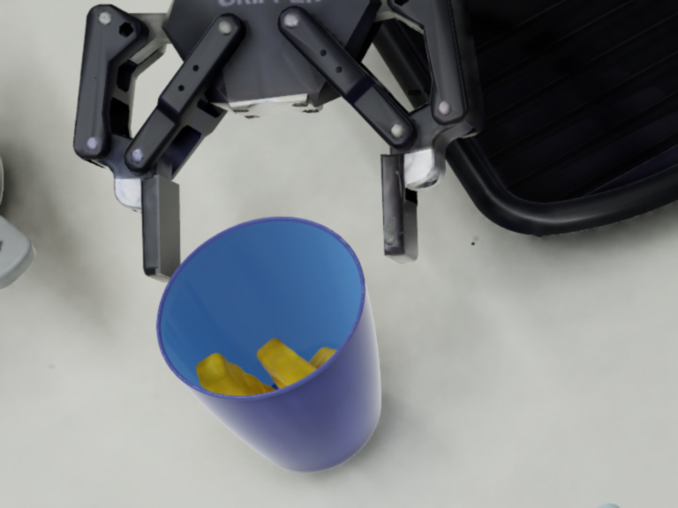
- dist point 551,87 to point 550,109 (inches): 0.4
- dist point 28,288 to point 27,106 (inches): 3.9
- dist point 305,169 to point 40,272 (inches): 4.6
- estimated depth of point 550,109 (inches): 40.0
- sensor-to-point 305,169 distance (inches): 40.7
